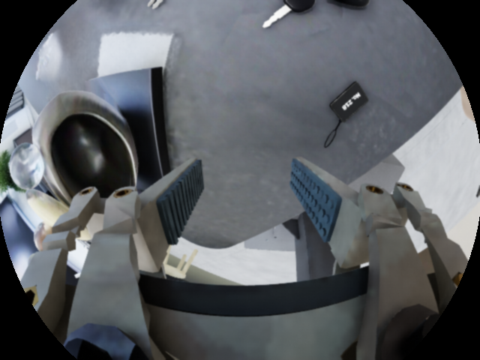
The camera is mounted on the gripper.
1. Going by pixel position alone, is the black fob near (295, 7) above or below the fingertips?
The black fob near (295, 7) appears above the fingertips in the shot.
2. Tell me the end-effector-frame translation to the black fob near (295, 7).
In the end effector's own frame, reaching the black fob near (295, 7) takes a move of 0.05 m to the right, 0.15 m up and 0.04 m forward.
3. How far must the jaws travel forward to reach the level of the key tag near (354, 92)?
0.06 m.
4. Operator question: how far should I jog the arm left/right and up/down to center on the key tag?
Just 0.12 m to the right and 0.07 m up.
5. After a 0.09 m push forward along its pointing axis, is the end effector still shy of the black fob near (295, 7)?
No
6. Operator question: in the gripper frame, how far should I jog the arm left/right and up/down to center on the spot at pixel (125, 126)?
The alignment correction needed for the spot at pixel (125, 126) in the gripper's frame is 0.13 m to the left and 0.04 m up.
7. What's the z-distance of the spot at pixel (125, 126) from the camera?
0.15 m from the camera.
